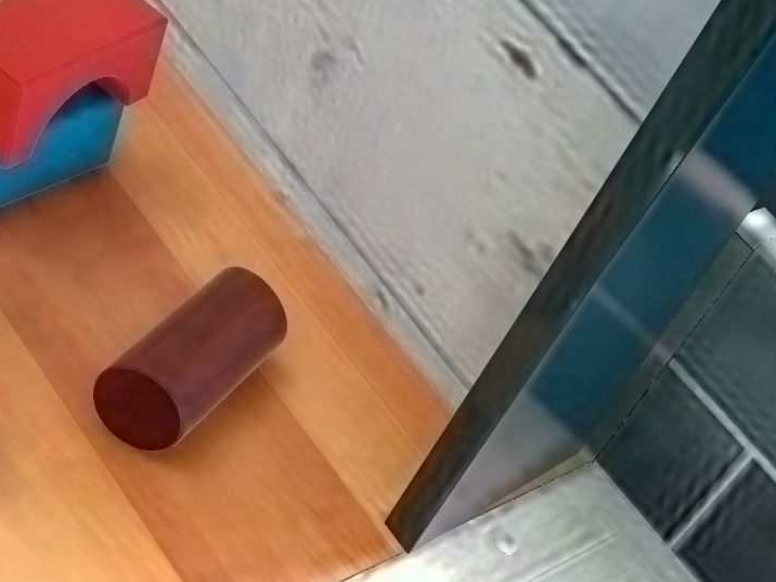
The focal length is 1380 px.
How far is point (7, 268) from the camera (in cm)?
39.8
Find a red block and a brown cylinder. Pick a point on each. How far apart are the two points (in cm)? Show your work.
Red block: pixel (43, 56), depth ≈ 37.0 cm
Brown cylinder: pixel (224, 343), depth ≈ 37.3 cm
Offset in the image plane ≈ 9.1 cm
Depth offset = 37.3 − 37.0 = 0.3 cm
Straight-line distance = √(offset in the image plane² + depth offset²) = √(9.1² + 0.3²) = 9.1 cm
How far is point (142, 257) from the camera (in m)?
0.419
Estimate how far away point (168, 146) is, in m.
0.455
